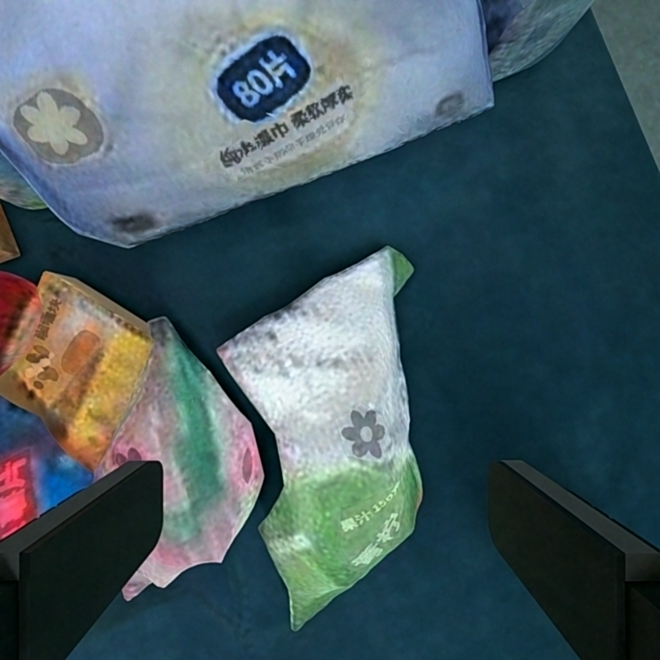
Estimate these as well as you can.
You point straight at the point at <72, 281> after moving 14 centimeters to the left and 7 centimeters up.
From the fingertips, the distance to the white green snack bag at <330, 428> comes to 5 centimeters.
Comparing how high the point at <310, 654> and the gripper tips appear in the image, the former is lower.
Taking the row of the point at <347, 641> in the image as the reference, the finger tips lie above it.
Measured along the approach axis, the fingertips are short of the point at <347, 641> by 10 centimeters.
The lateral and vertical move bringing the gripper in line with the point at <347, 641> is 1 centimeter to the right and 14 centimeters down.
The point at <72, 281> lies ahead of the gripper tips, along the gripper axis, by 9 centimeters.
